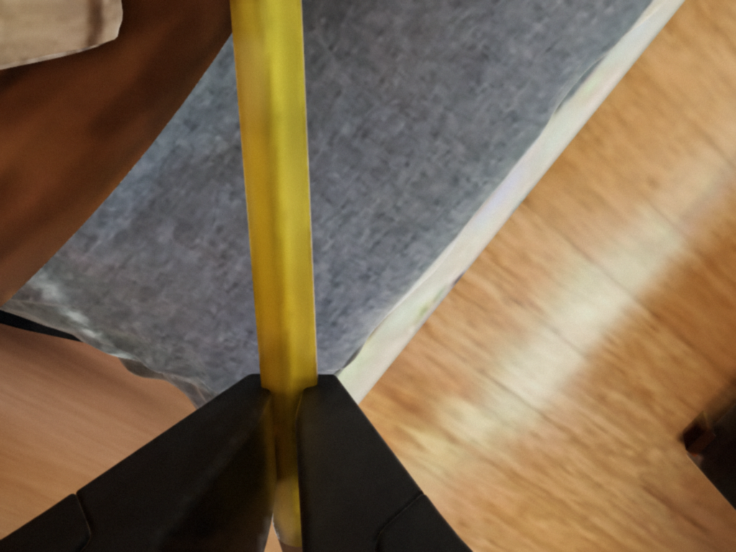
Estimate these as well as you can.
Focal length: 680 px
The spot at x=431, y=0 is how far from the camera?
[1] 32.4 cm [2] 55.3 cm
[2] 55.3 cm

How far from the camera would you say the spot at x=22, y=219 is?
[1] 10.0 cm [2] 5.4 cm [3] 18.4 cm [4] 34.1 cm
[1] 10.0 cm

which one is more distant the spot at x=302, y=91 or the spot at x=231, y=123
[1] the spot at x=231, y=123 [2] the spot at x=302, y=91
[1] the spot at x=231, y=123

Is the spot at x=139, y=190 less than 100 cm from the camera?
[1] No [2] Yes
[2] Yes

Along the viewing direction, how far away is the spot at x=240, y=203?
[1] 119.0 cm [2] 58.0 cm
[2] 58.0 cm

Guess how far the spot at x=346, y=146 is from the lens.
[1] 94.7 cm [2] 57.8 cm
[2] 57.8 cm

